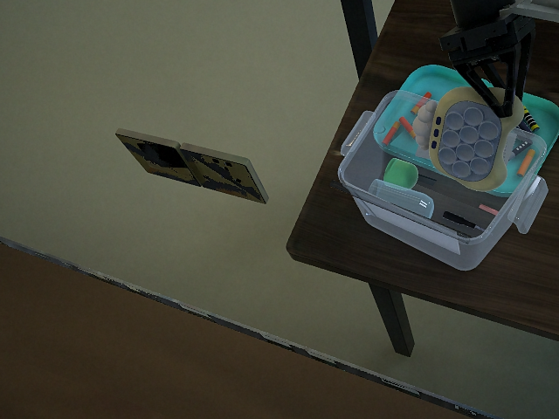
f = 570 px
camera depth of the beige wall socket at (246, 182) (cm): 63.9
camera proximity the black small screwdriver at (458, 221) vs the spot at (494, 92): spot at (494, 92)
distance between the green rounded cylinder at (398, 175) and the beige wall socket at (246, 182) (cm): 26.3
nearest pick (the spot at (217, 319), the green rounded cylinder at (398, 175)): green rounded cylinder at (398, 175)
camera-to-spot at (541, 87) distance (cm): 85.8
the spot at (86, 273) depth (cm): 180.3
